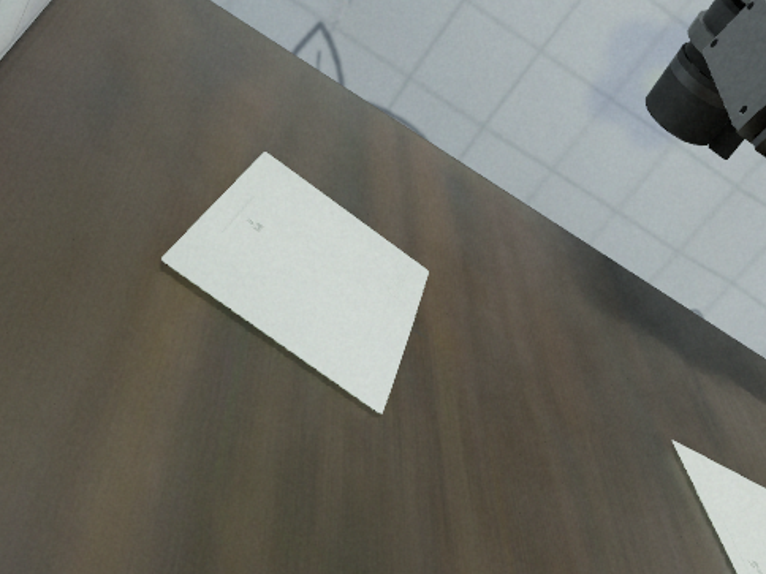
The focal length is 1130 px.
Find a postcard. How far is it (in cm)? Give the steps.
Location: (257, 256)
Endpoints: (212, 205), (406, 342)
Apparent size = √((406 − 212)² + (342 − 205)²) = 237 px
Actual size ≈ 9.3 cm
Depth = focal length × actual size / apparent size = 1130 × 9.3 / 237 = 44.3 cm
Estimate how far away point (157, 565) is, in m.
0.278
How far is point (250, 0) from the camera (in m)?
0.854
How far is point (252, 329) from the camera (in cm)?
39.1
